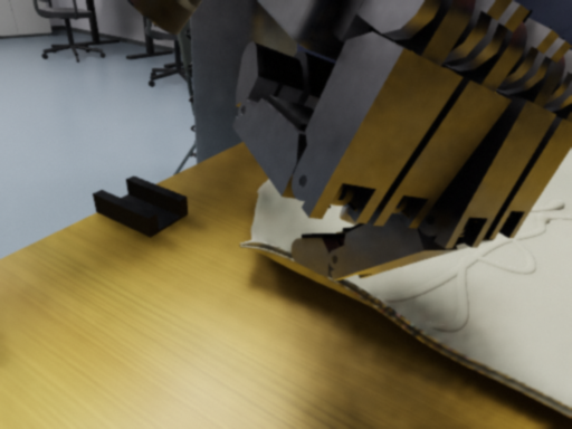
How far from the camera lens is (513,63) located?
11.4 cm

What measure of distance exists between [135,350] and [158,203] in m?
0.18

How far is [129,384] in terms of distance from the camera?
9.15 inches

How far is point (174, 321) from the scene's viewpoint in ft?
0.91

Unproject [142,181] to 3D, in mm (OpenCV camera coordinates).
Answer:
(-151, -35, 406)

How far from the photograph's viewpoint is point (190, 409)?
0.22m

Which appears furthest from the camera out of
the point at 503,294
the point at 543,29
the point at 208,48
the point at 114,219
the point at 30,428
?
the point at 208,48

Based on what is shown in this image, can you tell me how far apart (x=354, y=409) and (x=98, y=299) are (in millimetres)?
197

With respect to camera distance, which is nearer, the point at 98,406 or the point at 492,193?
the point at 492,193

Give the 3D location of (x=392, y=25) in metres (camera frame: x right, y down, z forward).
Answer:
(0.026, -0.047, 0.095)

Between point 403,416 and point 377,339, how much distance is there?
0.06 m

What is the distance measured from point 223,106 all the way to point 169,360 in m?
0.51

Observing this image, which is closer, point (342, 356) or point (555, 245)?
point (342, 356)

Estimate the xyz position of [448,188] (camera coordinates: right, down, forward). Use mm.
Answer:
(61, -10, 144)

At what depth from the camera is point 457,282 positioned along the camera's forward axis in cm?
32.9

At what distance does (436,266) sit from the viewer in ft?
1.14

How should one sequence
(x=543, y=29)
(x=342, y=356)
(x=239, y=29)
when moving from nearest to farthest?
(x=543, y=29) < (x=342, y=356) < (x=239, y=29)

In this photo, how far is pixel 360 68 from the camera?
103 mm

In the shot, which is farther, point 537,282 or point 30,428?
point 537,282

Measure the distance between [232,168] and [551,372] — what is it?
1.261ft

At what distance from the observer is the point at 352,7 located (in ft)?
0.35

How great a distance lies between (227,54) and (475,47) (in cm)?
57.5

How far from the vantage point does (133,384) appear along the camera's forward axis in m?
0.23
